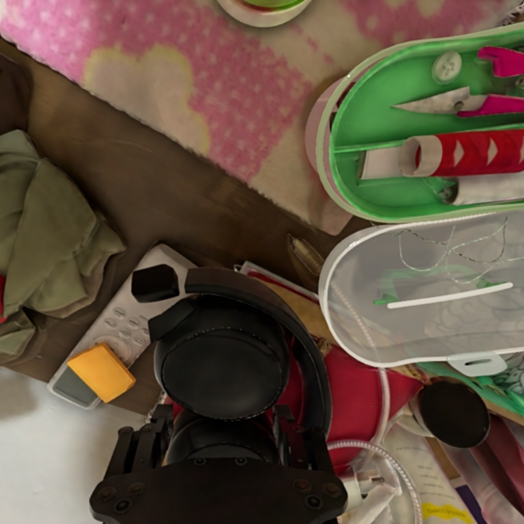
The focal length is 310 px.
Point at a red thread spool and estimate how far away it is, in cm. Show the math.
Pixel: (498, 145)
Opposite edges: (474, 131), (477, 174)
Span in pixels = sqrt((477 - 474)^2 + (174 - 131)^2) = 43 px
True span: about 1.8 cm
Depth = focal length * true span / span in pixels = 310 * 1.8 / 43 = 13.0 cm
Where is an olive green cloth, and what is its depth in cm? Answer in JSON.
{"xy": [49, 253], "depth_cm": 19.8}
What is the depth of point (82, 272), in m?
0.212
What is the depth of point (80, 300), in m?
0.220
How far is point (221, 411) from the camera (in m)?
0.165
